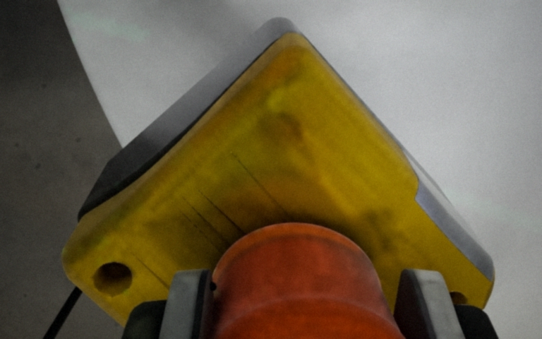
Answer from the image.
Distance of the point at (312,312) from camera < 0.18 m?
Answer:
yes
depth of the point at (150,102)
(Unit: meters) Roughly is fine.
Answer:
0.26 m
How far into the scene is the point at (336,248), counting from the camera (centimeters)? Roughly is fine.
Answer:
11 cm
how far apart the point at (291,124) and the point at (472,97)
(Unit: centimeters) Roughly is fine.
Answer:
17 cm
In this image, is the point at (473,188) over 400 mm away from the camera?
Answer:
no
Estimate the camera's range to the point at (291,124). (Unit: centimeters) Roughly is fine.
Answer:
12 cm
